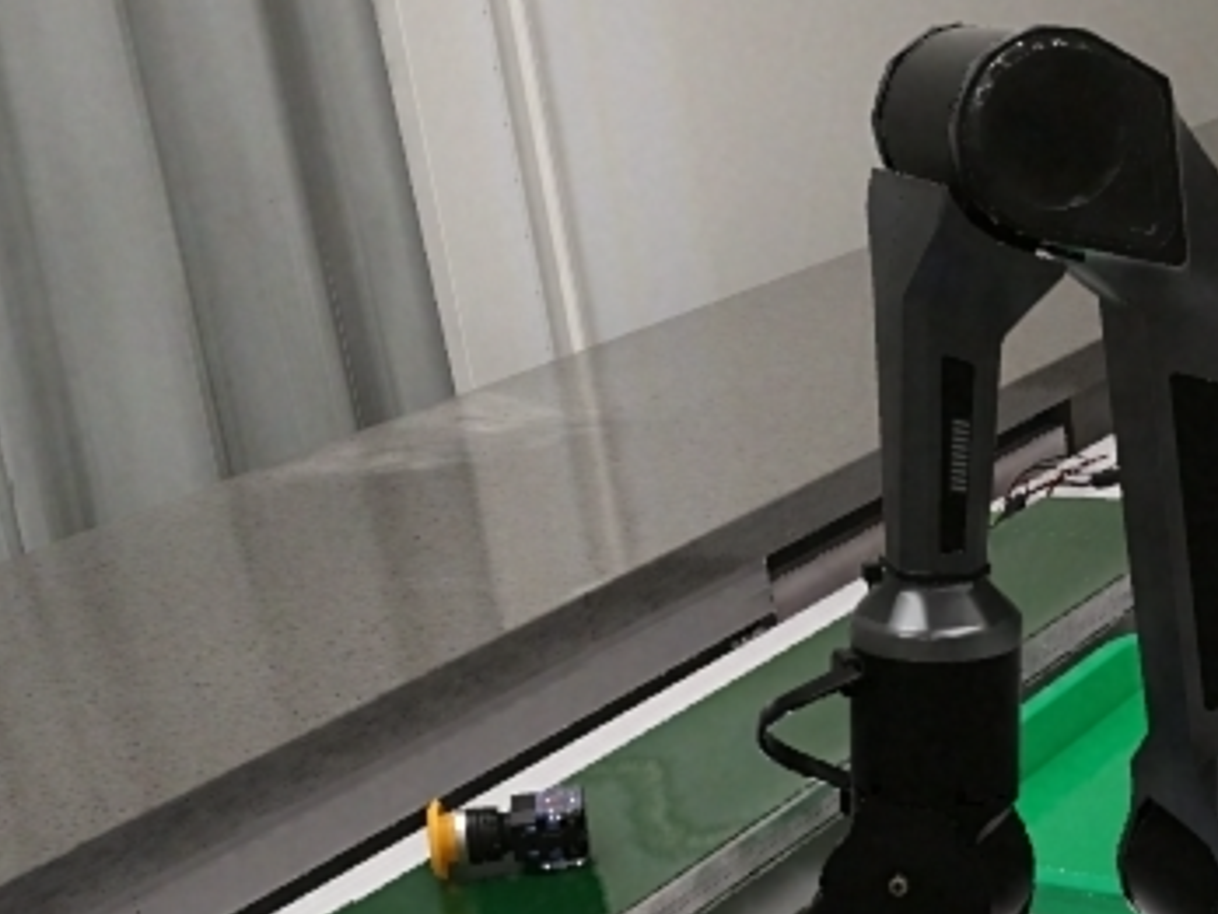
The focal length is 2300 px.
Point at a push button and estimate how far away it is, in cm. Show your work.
Position in the image: (565, 842)
Endpoints: (430, 840), (587, 825)
Size in the image = √((587 - 430)² + (840 - 825)²) = 158 px
True size ≈ 7.5 cm
Distance from the camera = focal length · true size / size in the image = 2300 · 7.5 / 158 = 109.2 cm
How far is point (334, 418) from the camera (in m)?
2.143
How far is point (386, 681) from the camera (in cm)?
135.4
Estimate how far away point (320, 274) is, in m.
2.120
